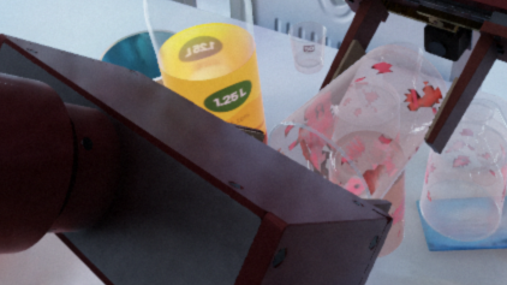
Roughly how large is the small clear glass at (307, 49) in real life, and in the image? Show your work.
Physical size ≈ 6.7 cm
Edge pixels: (307, 20), (307, 74)
Size in pixels = 74 − 20 = 54 px
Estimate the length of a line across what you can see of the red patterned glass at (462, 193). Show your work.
Physical size ≈ 10.9 cm
Edge pixels: (455, 240), (476, 113)
Size in pixels = √((476 − 455)² + (240 − 113)²) = 129 px
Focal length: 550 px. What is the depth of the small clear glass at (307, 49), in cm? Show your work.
Distance from the camera = focal length × physical size ÷ size in pixels = 550 × 6.7 ÷ 54 = 68.2 cm
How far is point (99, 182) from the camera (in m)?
0.15
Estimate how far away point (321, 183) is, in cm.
18.6
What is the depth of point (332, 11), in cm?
71.5
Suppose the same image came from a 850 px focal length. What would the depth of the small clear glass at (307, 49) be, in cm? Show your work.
Distance from the camera = focal length × physical size ÷ size in pixels = 850 × 6.7 ÷ 54 = 105.5 cm
